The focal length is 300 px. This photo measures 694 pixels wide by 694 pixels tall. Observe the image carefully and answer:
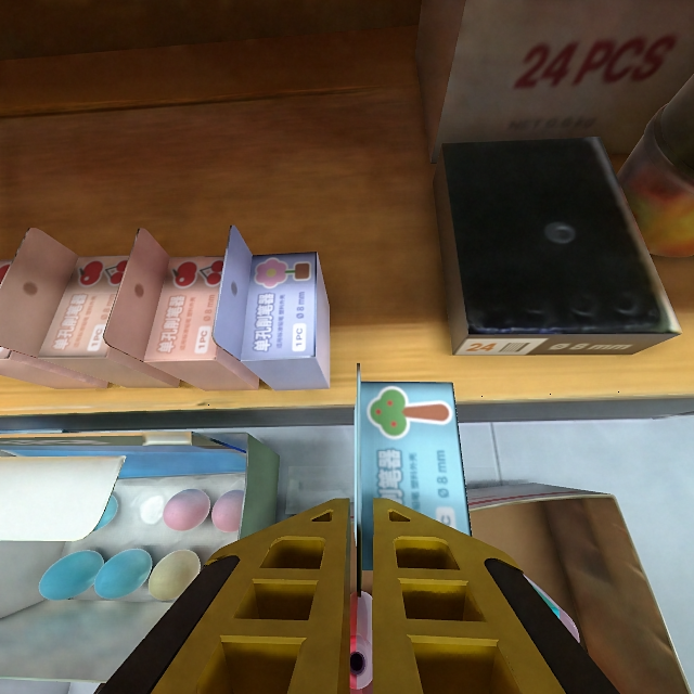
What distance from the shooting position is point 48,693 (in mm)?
217

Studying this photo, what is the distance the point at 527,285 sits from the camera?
16.5cm

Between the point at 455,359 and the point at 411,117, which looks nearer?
the point at 455,359

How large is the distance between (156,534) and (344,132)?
1.261ft

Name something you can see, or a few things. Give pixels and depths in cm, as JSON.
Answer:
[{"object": "periwinkle-blue box", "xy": [259, 299], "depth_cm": 14.1}, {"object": "blue egg sharpener", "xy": [64, 572], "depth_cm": 22.5}, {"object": "black display box", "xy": [594, 284], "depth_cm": 16.3}]

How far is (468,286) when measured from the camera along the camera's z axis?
167 millimetres

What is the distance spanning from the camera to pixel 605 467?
270 millimetres

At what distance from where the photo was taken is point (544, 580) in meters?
0.239

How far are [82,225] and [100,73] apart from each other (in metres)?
0.213

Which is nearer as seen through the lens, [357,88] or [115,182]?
[115,182]

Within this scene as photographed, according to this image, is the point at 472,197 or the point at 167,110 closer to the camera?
the point at 472,197

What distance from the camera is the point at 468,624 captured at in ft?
0.135

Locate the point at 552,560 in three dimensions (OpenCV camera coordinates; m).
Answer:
(0.165, 0.171, 0.244)

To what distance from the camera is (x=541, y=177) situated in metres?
0.193

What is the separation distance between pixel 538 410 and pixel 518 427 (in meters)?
0.065

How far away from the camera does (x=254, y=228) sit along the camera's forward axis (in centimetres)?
23.2

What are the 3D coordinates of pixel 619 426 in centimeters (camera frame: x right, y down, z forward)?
(25.3, 7.4, 28.2)

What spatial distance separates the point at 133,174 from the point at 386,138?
0.718ft
